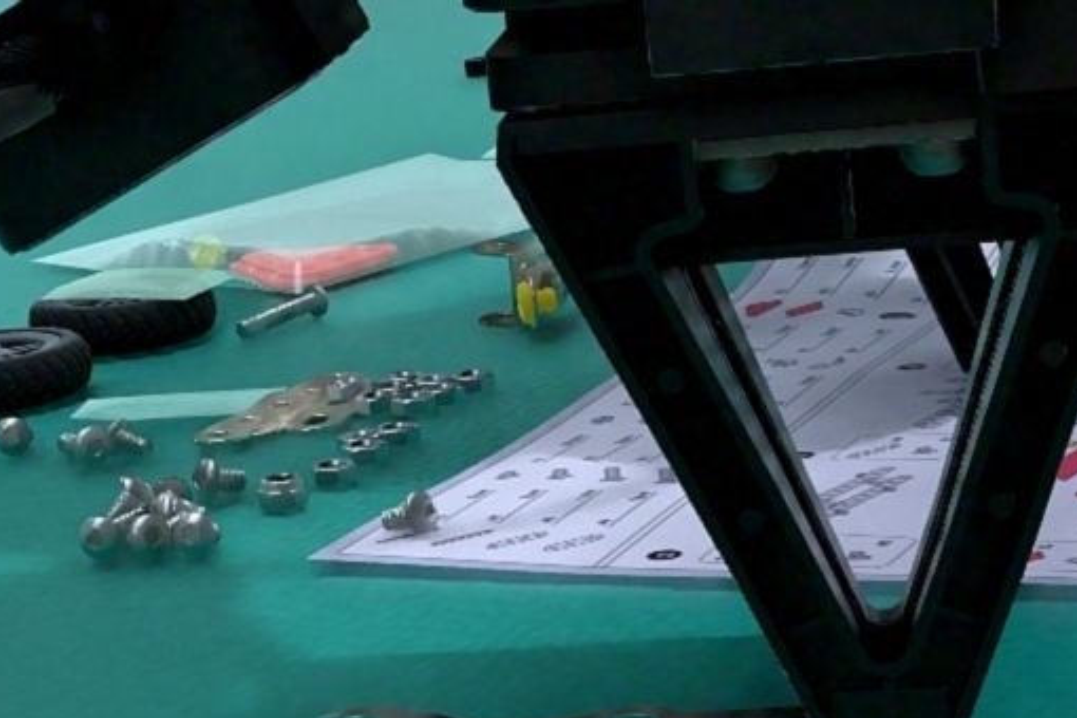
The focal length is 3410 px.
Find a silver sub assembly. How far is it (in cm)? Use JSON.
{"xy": [528, 275], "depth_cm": 61.8}
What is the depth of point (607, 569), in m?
0.461
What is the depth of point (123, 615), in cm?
47.1
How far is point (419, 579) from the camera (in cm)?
47.2
